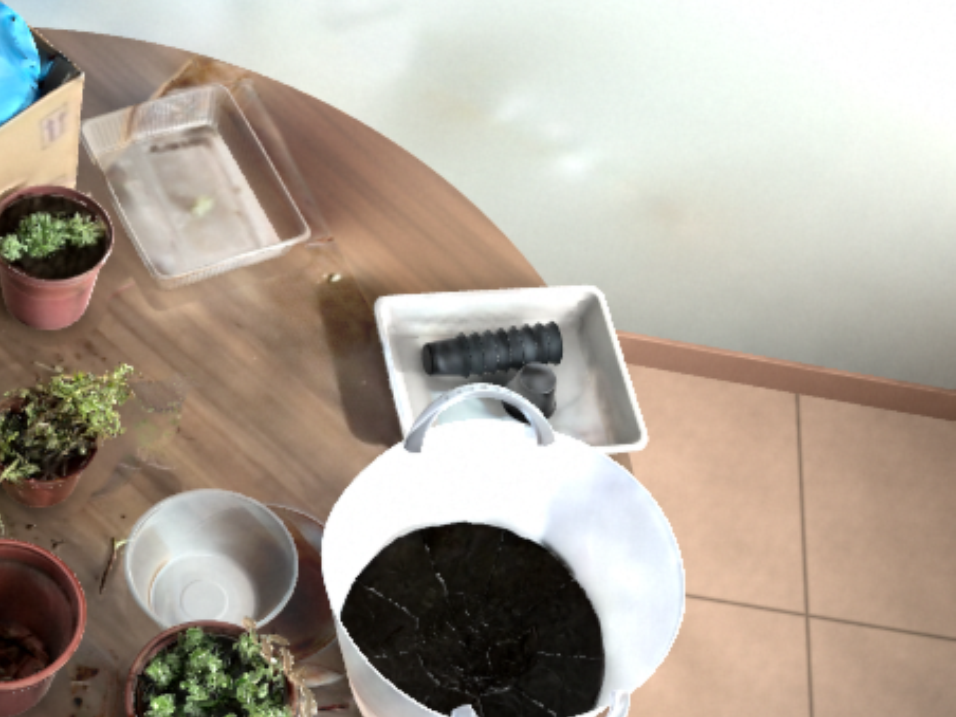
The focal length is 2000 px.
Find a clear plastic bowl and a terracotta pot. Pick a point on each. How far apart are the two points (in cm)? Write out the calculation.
Clear plastic bowl: pixel (191, 561), depth ~ 196.8 cm
Terracotta pot: pixel (178, 703), depth ~ 175.8 cm
Gap in the image plane ~ 10.3 cm
Depth gap = 196.8 - 175.8 = 21.0 cm
Distance = sqrt(gap in the image plane**2 + depth gap**2) = sqrt(10.3**2 + 21.0**2) = 23.4 cm
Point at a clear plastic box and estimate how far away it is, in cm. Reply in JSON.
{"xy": [218, 195], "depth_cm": 224.6}
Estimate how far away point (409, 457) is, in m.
1.857
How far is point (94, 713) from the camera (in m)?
1.859
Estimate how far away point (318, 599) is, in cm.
197.3
